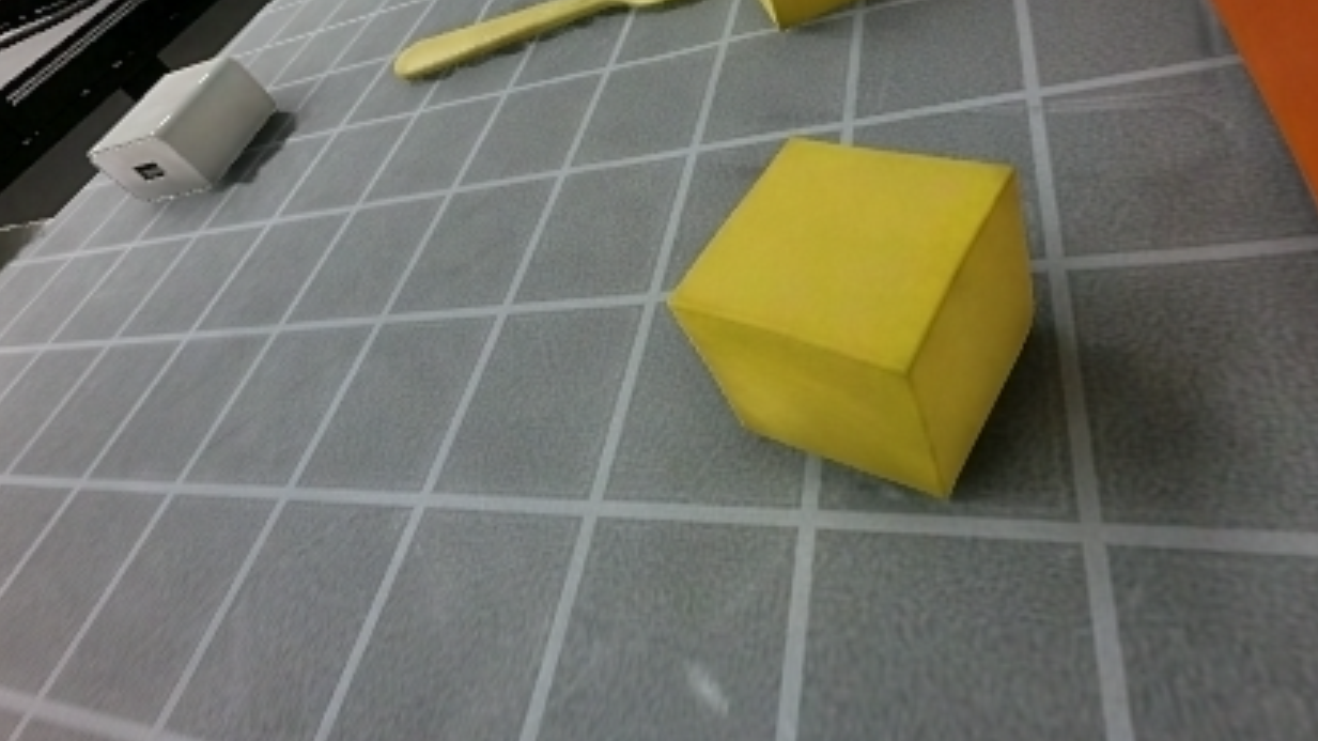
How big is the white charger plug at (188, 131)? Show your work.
Actual size ≈ 6.7 cm
Opposite edges: (128, 192), (249, 71)
Apparent size = √((249 − 128)² + (192 − 71)²) = 171 px
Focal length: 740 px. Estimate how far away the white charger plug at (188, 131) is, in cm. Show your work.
Distance from the camera = focal length × actual size ÷ apparent size = 740 × 6.7 ÷ 171 = 29.0 cm
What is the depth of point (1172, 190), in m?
0.127
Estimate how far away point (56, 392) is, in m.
0.229
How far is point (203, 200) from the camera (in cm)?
28.2
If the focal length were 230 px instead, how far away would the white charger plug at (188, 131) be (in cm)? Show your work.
Distance from the camera = focal length × actual size ÷ apparent size = 230 × 6.7 ÷ 171 = 9.0 cm
